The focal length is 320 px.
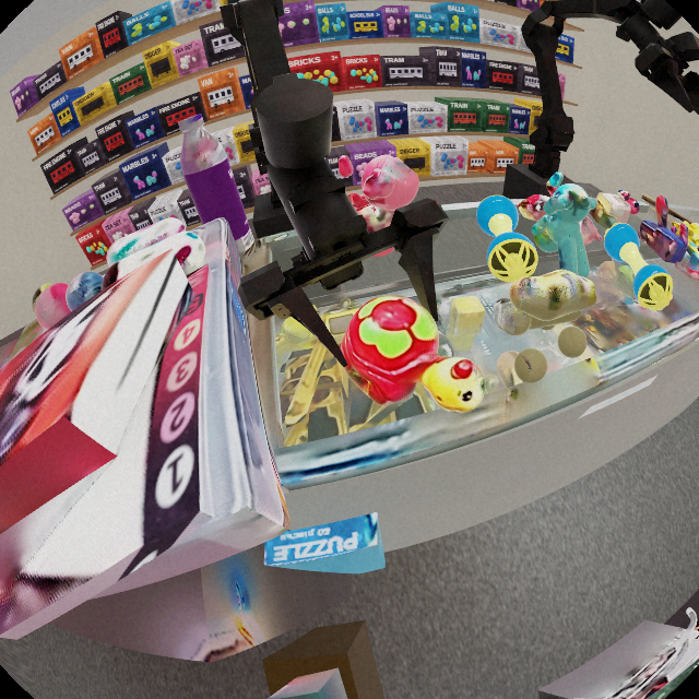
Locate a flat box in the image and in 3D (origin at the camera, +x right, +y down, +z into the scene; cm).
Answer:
(73,556), at (-15.2, 11.4, 10.6)

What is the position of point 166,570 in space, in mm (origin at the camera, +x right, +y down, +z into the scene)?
(-126, 153, 162)

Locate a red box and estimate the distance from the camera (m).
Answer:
(56,401), 0.118 m

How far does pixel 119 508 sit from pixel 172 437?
5.2 cm

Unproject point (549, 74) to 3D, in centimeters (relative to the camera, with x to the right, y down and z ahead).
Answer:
(44.2, -60.6, 43.3)

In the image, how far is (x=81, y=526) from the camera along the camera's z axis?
0.118m

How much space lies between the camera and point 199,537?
5.64 inches

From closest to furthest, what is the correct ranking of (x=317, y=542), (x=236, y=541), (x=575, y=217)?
(x=236, y=541), (x=317, y=542), (x=575, y=217)

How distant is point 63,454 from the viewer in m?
0.121

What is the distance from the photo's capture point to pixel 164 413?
0.164 meters

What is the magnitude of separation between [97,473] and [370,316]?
217 millimetres

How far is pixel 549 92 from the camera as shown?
456 mm

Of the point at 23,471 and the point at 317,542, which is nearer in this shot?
the point at 23,471

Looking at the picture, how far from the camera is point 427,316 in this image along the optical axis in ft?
0.813

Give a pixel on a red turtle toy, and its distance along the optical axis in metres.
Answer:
[394, 340], 0.232 metres

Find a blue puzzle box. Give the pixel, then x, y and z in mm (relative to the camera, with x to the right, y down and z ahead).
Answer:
(348,546), at (0, 160, 230)

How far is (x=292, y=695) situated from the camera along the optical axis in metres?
0.283

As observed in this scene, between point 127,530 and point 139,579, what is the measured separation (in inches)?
3.57

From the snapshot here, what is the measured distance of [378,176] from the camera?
31.3 centimetres

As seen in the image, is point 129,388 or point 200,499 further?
point 129,388

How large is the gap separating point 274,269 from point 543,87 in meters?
0.756
